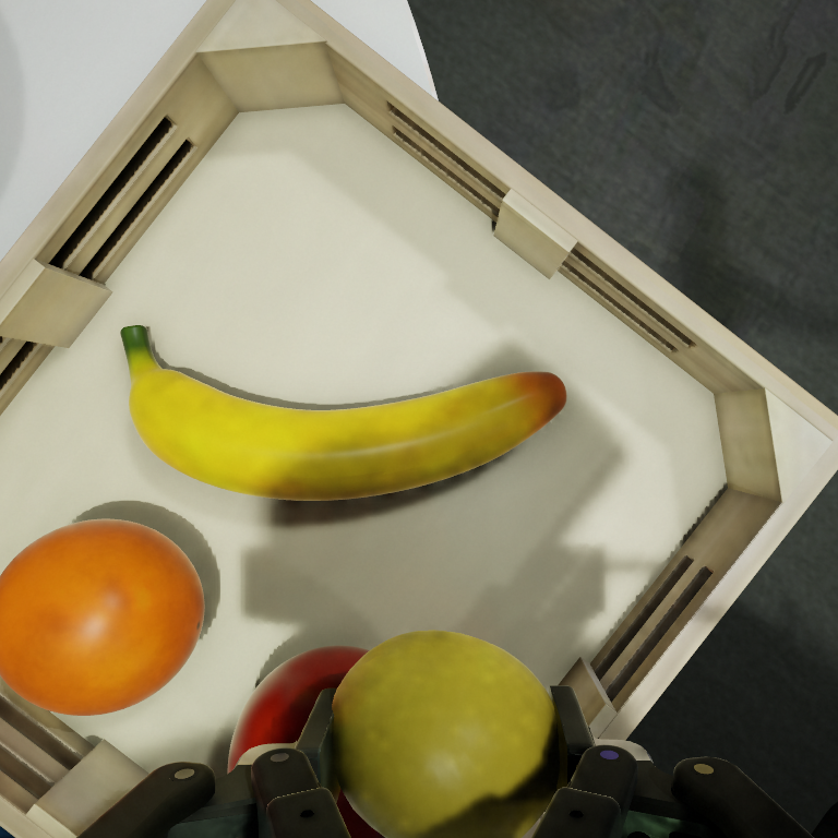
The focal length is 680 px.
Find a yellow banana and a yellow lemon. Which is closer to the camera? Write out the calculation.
Yellow banana: at (211, 443), depth ~ 25.2 cm
Yellow lemon: at (456, 715), depth ~ 15.9 cm
Depths: 15.9 < 25.2
Closer: yellow lemon
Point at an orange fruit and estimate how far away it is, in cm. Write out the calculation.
Pixel: (108, 582)
Endpoints: (64, 526), (125, 707)
Apparent span = sqrt((125 - 64)**2 + (707 - 526)**2) = 191 px
True span ~ 6.8 cm
Distance from the camera = focal length * true span / apparent span = 680 * 6.8 / 191 = 24.2 cm
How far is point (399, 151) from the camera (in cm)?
29.2
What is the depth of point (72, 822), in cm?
24.7
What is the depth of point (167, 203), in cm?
29.1
